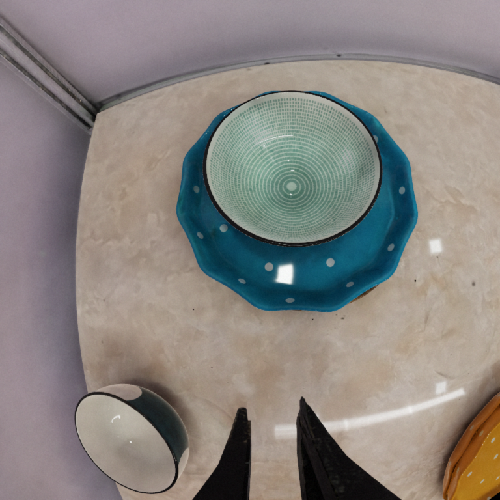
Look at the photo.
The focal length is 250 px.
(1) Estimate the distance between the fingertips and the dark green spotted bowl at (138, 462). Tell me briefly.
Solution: About 22.3 cm straight-line.
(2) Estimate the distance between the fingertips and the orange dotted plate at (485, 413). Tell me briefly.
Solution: About 27.5 cm straight-line.
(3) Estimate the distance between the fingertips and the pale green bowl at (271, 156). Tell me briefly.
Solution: About 17.5 cm straight-line.
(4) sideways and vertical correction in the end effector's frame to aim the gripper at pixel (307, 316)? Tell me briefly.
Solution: Move the gripper 4.0 cm right and 3.1 cm down.
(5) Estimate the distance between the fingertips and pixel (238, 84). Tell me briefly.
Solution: About 32.2 cm straight-line.
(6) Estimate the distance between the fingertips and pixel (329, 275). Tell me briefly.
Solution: About 12.0 cm straight-line.
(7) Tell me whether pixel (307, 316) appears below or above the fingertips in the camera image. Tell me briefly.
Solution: In the camera image, pixel (307, 316) is above the fingertips.
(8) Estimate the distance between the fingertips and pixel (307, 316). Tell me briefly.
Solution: About 12.8 cm straight-line.
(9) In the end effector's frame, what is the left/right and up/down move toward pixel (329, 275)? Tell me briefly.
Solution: Shift 5.1 cm right and 1.3 cm up.
